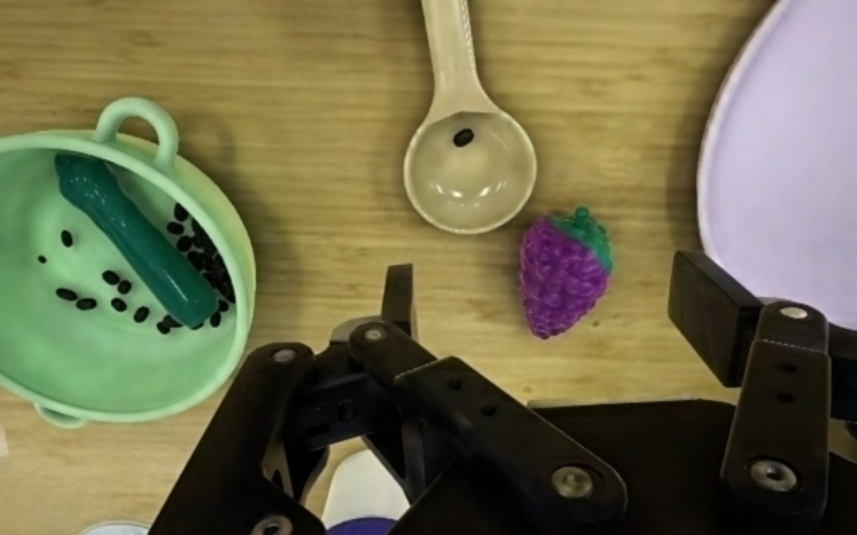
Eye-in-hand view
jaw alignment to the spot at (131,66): Left 179mm / up 50mm.
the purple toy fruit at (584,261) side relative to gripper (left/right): Right.
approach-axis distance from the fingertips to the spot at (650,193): 141mm.
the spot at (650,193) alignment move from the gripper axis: Right 87mm / down 16mm.
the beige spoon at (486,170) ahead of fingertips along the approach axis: 137mm.
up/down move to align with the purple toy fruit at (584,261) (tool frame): Down 38mm.
